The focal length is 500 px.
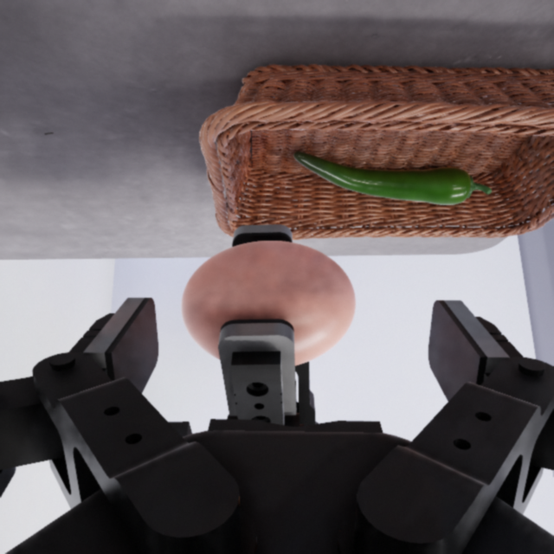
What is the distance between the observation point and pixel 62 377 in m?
0.101

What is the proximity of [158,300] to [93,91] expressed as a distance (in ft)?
3.642

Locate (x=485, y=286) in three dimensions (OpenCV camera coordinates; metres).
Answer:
(0.601, 0.029, 1.438)

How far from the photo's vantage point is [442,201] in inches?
17.00

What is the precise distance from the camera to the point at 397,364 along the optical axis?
54.28 inches

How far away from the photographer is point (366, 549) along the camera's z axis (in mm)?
59

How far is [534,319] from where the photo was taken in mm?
1450

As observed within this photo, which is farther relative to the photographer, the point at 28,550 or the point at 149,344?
the point at 149,344

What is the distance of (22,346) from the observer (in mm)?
918

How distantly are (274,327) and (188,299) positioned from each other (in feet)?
0.111

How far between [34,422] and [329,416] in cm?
130.1

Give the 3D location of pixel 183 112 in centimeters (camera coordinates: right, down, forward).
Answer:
(-7.1, -12.6, 38.0)

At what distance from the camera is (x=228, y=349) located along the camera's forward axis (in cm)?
14.4

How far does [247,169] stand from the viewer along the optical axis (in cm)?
42.3

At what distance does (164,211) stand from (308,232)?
192 millimetres

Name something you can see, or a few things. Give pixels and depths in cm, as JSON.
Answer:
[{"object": "green chili pepper", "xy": [443, 190], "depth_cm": 42.4}]

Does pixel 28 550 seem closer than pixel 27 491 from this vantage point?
Yes

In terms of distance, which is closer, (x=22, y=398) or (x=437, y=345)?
(x=22, y=398)
